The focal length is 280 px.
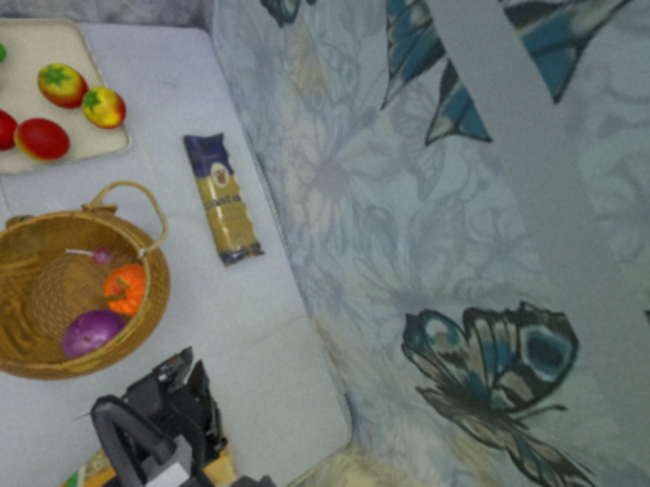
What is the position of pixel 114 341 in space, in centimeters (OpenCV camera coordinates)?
(-27.8, 12.6, 33.3)

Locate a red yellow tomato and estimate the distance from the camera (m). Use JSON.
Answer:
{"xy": [29, 135], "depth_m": 0.394}

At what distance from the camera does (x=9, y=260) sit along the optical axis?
36.9cm

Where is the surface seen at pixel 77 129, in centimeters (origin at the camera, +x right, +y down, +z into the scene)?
(-48.0, -21.5, 48.4)

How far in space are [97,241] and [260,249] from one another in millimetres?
292

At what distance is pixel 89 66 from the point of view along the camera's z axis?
0.521 metres

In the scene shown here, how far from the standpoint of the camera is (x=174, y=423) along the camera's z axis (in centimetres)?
18.2

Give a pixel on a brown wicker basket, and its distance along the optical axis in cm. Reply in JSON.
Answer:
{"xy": [22, 317], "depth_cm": 38.0}

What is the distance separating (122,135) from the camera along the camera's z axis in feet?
1.704

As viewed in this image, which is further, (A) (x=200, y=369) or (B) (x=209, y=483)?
(A) (x=200, y=369)

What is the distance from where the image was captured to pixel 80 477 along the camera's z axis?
1.211 feet

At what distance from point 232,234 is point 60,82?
0.390 m

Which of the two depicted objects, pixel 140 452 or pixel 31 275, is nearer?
pixel 140 452

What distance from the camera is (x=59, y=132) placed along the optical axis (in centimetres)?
42.3

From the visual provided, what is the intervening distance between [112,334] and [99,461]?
185 mm

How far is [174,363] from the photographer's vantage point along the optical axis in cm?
22.4

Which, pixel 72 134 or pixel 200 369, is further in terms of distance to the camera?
pixel 72 134

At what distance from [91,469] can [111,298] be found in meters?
0.248

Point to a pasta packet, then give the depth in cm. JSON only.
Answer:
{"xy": [237, 243], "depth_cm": 55.9}

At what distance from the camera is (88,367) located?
0.331 metres
